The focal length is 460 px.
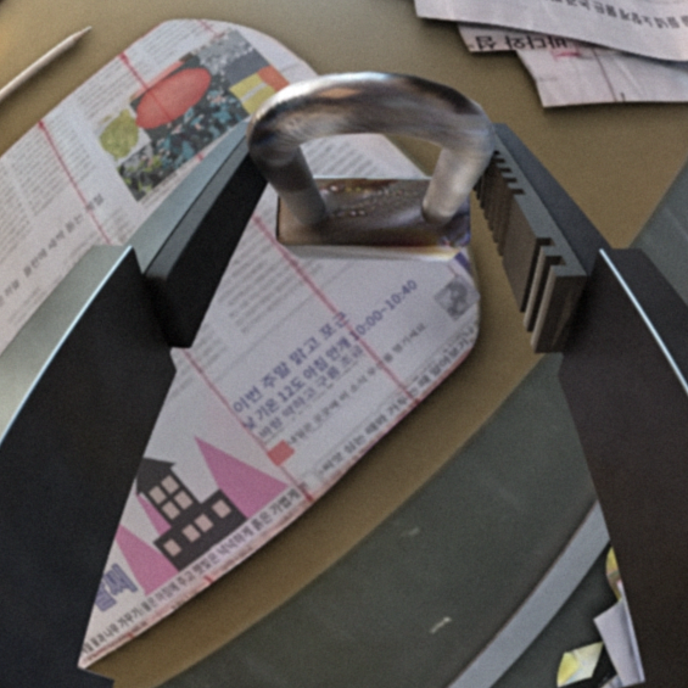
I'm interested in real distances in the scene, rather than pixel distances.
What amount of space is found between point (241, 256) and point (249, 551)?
161mm

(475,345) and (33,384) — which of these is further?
(475,345)

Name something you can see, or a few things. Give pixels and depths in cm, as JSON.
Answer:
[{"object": "long metal ruler", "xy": [568, 572], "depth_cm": 23.5}, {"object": "metal block", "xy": [344, 234], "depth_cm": 12.2}]

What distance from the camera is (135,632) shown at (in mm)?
231

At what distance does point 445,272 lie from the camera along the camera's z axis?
0.242m

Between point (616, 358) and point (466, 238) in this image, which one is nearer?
point (616, 358)

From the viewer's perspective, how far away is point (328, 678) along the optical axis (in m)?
0.237

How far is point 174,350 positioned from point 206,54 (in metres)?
0.192

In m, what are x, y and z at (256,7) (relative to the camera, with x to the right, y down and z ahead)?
(-0.069, -0.235, 0.264)

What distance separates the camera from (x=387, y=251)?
0.429ft

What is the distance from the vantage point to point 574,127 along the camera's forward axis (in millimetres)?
256

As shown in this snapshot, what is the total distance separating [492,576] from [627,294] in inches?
10.04

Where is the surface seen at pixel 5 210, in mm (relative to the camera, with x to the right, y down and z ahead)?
(-233, -75, 248)

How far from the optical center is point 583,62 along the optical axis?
0.250m

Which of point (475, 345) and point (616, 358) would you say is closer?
point (616, 358)

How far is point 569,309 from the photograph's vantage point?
4.7 cm

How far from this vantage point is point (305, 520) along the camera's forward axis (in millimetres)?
243
